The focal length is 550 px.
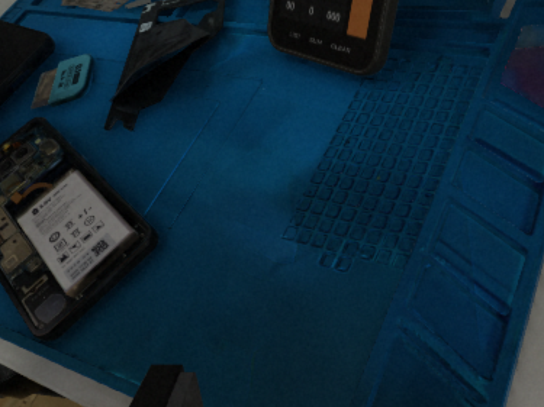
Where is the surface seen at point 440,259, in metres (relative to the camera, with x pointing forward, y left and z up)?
(0.216, -0.069, -0.023)

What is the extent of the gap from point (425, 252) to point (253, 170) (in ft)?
0.35

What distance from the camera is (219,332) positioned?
0.796 ft

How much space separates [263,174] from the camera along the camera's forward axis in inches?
11.18

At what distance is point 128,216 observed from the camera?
0.30 metres

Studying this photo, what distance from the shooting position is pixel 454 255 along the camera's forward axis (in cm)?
21.5

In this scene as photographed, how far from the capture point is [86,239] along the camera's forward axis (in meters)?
0.29

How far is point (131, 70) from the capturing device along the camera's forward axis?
14.65 inches

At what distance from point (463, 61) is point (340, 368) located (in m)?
0.17

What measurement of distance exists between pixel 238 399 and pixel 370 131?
14.0 centimetres

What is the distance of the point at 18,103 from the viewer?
0.41m

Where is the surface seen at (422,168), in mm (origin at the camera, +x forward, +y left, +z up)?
(247, -70, 16)

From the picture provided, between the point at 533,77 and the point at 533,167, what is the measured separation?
52 mm

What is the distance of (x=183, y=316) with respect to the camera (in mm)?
255

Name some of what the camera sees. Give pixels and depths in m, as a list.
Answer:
- white battery (68,229): 0.299 m
- dark phone plate (154,45): 0.374 m
